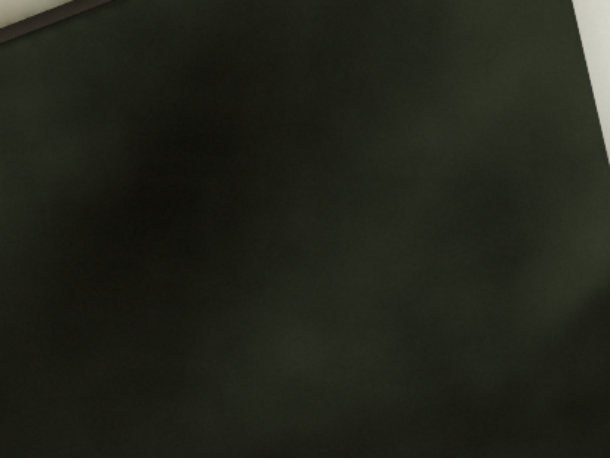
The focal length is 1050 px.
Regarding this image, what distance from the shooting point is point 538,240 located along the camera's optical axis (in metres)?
0.116

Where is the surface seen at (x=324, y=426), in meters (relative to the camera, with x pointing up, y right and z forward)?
(-0.023, 0.002, 0.123)

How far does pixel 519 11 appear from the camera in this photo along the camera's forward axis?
104 millimetres

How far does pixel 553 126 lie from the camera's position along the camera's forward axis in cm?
11.0

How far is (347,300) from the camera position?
116mm

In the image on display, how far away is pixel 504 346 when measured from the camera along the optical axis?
12.2cm

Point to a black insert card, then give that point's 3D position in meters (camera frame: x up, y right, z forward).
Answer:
(324, 240), at (-0.001, 0.002, 0.113)

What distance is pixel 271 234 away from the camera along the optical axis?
0.111m

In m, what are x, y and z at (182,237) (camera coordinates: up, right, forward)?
(-0.001, -0.013, 0.110)

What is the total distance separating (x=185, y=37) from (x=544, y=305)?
0.167 feet

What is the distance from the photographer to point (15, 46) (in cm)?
9.9

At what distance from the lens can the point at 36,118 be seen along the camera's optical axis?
10.2 centimetres

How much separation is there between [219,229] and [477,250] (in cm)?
2.9
